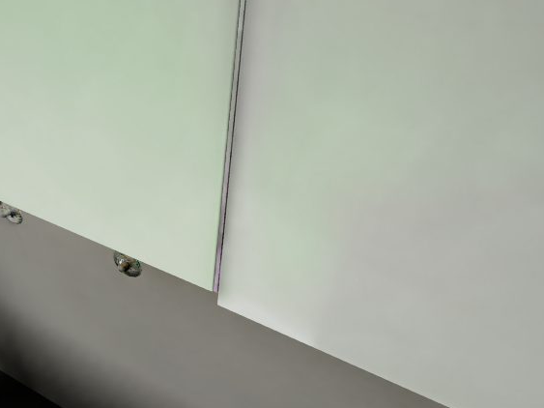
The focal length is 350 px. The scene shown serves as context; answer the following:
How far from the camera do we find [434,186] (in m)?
0.150

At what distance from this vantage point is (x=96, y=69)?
0.191 meters

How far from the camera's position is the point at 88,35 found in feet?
0.600

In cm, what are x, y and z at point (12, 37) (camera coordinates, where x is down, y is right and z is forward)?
(-9.6, -15.0, 20.4)

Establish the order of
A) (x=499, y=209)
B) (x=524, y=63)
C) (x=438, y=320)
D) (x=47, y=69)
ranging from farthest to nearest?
(x=47, y=69) → (x=438, y=320) → (x=499, y=209) → (x=524, y=63)

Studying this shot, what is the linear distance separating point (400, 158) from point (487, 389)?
0.464ft

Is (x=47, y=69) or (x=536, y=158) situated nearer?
(x=536, y=158)

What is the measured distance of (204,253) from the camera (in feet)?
0.738

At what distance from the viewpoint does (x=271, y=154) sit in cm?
17.4

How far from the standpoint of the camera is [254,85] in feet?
0.530

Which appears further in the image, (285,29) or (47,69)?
(47,69)

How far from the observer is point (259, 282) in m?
0.219

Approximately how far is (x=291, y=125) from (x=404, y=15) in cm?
6.2

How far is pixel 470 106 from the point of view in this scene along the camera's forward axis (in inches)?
5.20

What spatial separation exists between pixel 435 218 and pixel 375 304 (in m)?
0.062

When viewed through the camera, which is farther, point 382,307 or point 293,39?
point 382,307

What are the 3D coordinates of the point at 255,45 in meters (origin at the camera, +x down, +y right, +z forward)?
(-0.069, -0.007, 0.153)

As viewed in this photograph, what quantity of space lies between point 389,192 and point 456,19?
0.071 m

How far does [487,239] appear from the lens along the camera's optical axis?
0.498ft

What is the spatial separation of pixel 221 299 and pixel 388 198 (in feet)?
0.451

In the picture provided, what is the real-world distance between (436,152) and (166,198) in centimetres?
15.2

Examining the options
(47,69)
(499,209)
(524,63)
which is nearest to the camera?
(524,63)

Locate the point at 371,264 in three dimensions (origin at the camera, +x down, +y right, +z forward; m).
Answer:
(0.032, 0.052, 0.181)
